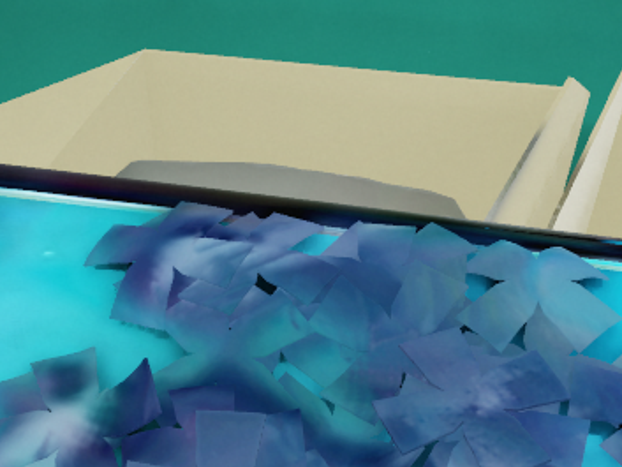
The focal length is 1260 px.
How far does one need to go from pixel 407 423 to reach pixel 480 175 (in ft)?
2.591

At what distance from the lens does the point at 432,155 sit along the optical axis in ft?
4.547

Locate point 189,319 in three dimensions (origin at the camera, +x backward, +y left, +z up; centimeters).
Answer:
(-72.3, 7.0, -5.0)

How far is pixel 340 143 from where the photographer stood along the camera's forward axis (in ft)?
4.549

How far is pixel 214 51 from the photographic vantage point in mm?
1959

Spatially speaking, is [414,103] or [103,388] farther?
[414,103]

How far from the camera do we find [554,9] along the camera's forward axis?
6.681ft

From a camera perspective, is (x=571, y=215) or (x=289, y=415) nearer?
(x=289, y=415)

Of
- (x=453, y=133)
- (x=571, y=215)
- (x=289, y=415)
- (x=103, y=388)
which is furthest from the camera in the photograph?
(x=453, y=133)

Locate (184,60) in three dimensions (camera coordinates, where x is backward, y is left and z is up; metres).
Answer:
(-1.316, 0.132, 0.180)

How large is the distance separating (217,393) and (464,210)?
2.674 ft

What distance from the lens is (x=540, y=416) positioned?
0.651 m

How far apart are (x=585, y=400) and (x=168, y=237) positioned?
261 millimetres

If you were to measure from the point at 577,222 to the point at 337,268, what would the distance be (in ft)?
2.237

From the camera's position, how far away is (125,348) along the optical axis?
72.5cm

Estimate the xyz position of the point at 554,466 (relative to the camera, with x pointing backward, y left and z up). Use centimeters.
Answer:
(-62.9, -12.2, -11.7)

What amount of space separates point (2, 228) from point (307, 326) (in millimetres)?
209

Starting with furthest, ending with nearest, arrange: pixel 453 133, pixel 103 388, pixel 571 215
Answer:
pixel 453 133, pixel 571 215, pixel 103 388

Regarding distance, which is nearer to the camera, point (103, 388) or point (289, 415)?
point (289, 415)

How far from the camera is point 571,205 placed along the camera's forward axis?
1.222 m

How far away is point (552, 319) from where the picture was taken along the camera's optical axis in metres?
0.713

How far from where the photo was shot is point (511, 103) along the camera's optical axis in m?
1.310

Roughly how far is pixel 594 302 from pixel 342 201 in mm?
630
